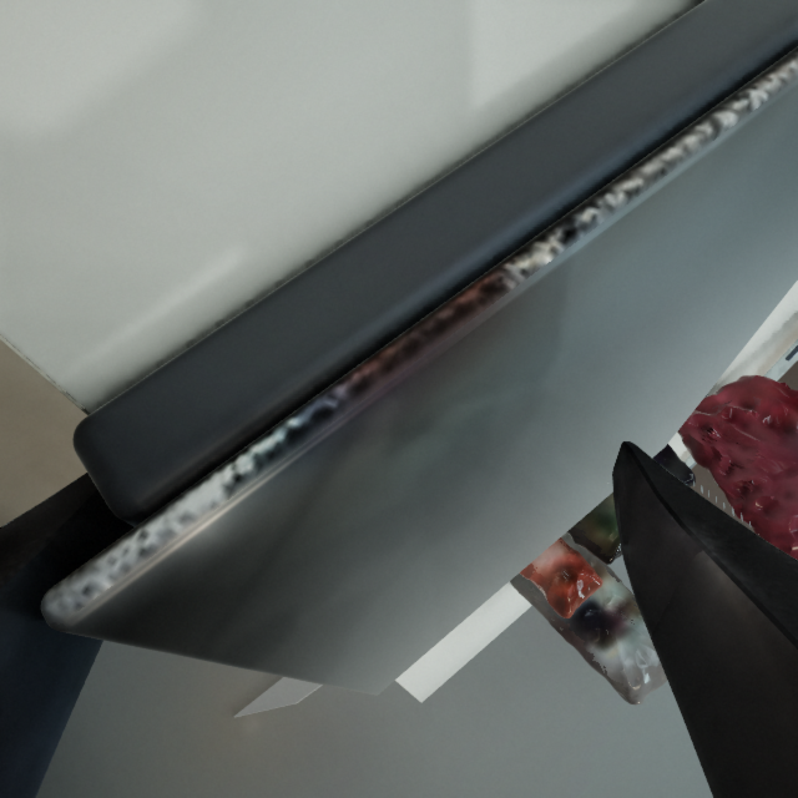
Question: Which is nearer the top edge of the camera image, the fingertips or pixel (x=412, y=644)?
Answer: the fingertips

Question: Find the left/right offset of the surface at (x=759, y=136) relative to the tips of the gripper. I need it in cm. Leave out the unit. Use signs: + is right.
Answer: 6.6

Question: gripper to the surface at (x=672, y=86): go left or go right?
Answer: right

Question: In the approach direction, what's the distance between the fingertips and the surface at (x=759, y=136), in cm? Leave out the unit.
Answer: 3.0

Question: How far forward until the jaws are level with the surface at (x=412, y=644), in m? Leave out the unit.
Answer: 0.070

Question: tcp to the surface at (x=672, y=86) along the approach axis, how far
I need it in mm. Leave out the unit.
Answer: 29

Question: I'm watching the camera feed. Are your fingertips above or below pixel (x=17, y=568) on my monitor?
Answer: above

